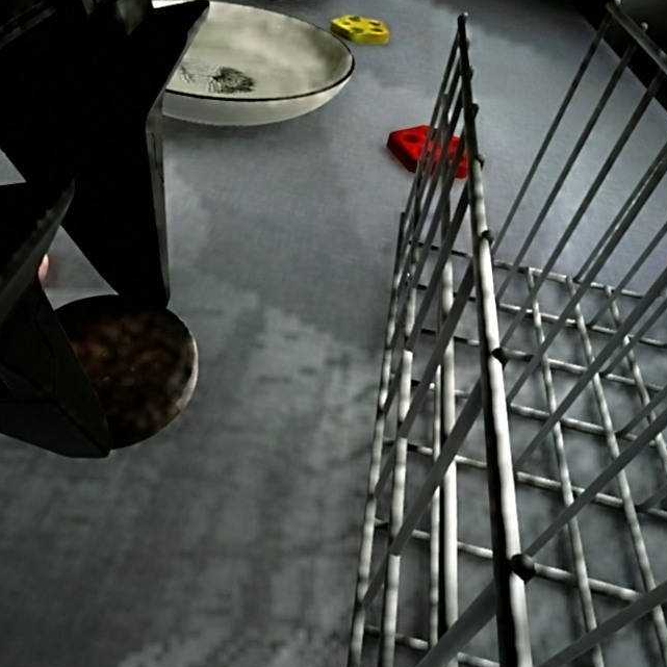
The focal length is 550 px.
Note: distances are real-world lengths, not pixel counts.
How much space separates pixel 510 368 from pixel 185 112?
20.9cm

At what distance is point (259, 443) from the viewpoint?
177 mm

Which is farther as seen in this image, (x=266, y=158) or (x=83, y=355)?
(x=266, y=158)

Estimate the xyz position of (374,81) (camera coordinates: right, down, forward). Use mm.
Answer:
(30, -194, 419)

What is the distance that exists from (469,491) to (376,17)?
519mm

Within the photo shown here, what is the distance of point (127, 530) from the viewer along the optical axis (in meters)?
0.149

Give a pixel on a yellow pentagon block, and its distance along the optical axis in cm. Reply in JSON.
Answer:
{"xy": [379, 32], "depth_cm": 48.3}

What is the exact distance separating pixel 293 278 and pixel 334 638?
0.452 ft

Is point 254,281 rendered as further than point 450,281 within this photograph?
Yes

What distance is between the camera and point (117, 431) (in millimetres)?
120

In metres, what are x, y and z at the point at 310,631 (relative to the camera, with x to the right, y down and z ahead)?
(-0.007, 0.074, 0.143)

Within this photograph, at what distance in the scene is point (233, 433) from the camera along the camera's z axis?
177 millimetres

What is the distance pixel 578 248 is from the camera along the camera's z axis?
29.9cm

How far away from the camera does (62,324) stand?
0.138 metres

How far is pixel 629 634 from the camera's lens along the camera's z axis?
163mm

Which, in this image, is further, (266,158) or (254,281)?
(266,158)

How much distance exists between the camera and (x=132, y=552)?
14.5cm

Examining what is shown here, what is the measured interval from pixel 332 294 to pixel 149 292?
0.100 meters
